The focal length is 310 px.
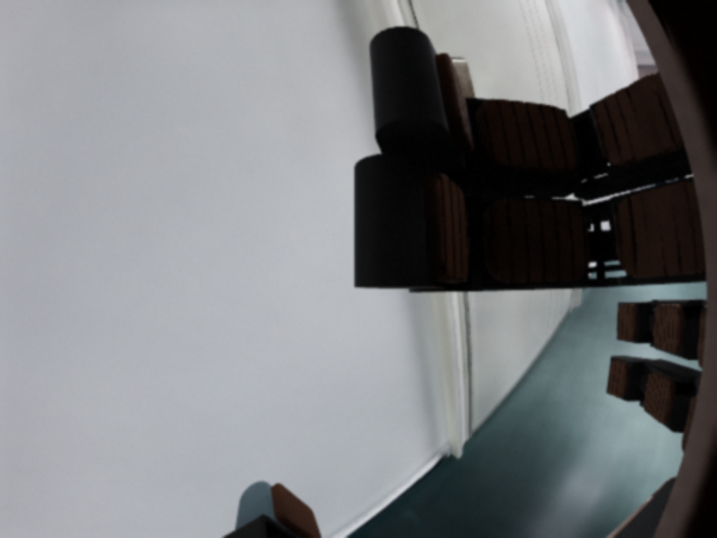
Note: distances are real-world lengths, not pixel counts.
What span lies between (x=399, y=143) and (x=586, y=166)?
57 millimetres

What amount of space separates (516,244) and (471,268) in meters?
0.011

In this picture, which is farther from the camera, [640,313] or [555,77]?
[555,77]

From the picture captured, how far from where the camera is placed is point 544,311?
1105 mm

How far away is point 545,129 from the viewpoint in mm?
59

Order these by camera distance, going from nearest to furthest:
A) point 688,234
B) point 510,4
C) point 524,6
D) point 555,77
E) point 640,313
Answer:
point 688,234
point 640,313
point 510,4
point 524,6
point 555,77

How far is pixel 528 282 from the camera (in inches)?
2.36

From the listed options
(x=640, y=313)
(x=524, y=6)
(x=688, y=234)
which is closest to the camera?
(x=688, y=234)

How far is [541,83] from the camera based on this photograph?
786 millimetres

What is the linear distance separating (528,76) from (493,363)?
91.7cm

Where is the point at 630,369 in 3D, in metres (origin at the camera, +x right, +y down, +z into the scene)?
(0.128, 0.047, 0.102)

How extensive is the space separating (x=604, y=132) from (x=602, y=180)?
1.2cm

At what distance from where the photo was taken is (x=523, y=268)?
58mm

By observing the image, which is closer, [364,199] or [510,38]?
[364,199]

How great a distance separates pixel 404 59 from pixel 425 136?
0.51 inches

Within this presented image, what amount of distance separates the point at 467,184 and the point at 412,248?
0.034 m

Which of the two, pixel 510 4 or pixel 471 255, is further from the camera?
pixel 510 4

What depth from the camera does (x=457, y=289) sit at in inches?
2.54

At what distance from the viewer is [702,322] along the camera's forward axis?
4.9 centimetres

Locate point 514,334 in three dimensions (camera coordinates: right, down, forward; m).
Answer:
(0.533, 0.222, 0.963)

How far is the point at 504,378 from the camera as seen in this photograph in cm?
101.6

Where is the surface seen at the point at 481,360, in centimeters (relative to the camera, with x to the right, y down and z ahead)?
(36.4, 27.3, 85.5)

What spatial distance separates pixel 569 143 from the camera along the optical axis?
5.7cm
